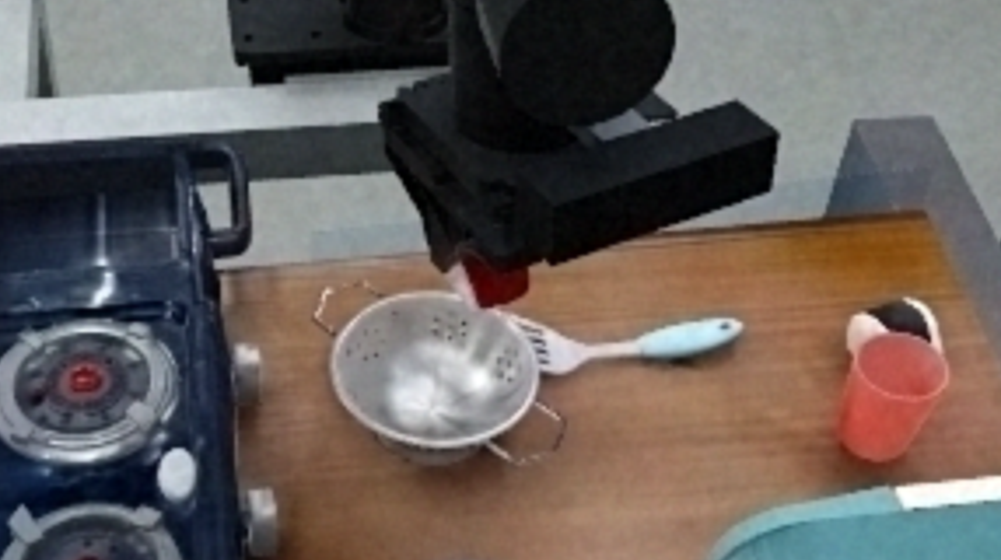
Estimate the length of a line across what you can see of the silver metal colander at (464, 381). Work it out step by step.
True size ~ 9.8 cm
Edges: (329, 365), (538, 390)
Size in the image = sqrt((538 - 329)**2 + (390 - 365)**2) = 210 px
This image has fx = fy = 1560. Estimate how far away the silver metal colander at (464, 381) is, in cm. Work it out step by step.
Depth = focal length * true size / size in the image = 1560 * 9.8 / 210 = 72.8 cm
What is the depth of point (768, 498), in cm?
72.7
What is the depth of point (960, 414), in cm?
76.2
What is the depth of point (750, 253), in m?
0.839
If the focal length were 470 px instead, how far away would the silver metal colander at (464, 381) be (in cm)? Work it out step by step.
Depth = focal length * true size / size in the image = 470 * 9.8 / 210 = 21.9 cm
